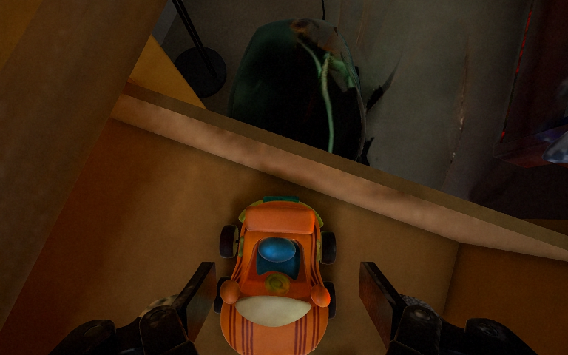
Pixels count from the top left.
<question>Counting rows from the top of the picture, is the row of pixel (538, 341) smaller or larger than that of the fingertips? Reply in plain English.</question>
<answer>The row number is larger for pixel (538, 341).</answer>
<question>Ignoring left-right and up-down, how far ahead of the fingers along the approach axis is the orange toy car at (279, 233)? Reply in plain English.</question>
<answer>The orange toy car is 2.6 centimetres ahead.</answer>
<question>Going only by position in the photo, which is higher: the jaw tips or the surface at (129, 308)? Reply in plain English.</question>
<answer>In the photo, the jaw tips appear higher than the surface at (129, 308).</answer>
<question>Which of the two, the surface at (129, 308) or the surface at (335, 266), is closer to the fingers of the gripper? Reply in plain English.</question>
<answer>Should be the surface at (335, 266).</answer>
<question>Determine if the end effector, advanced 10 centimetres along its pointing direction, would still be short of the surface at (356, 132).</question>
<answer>yes</answer>
